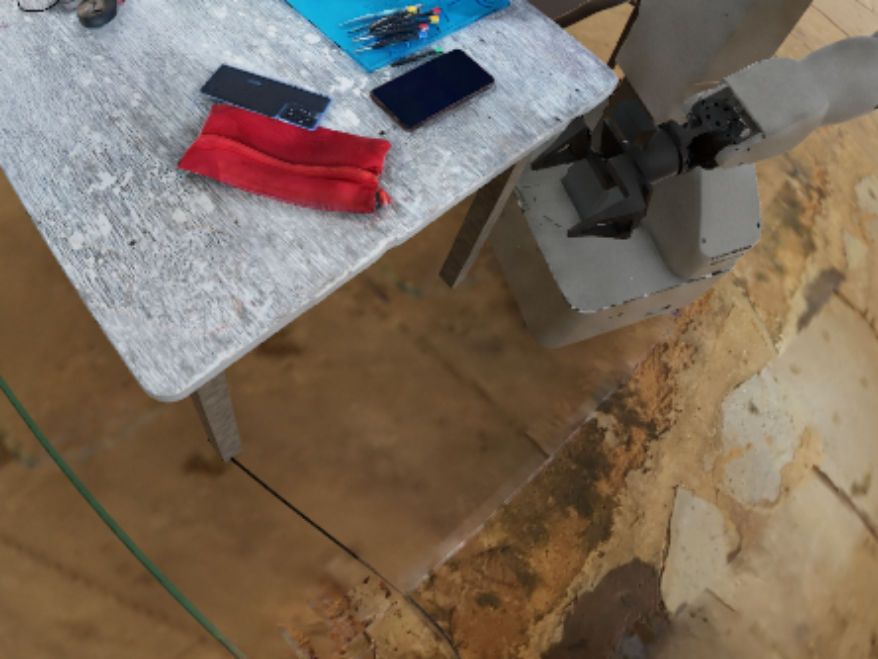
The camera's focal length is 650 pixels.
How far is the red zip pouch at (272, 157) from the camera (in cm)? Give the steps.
Physical size ≈ 21.9 cm
Edge pixels: (195, 140), (377, 180)
Size in the image = √((377 − 195)² + (180 − 140)²) = 186 px
Distance from the camera = focal length × physical size / size in the image = 650 × 21.9 / 186 = 76.5 cm
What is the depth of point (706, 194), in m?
1.18
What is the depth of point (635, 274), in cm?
127.4
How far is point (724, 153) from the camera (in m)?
0.65
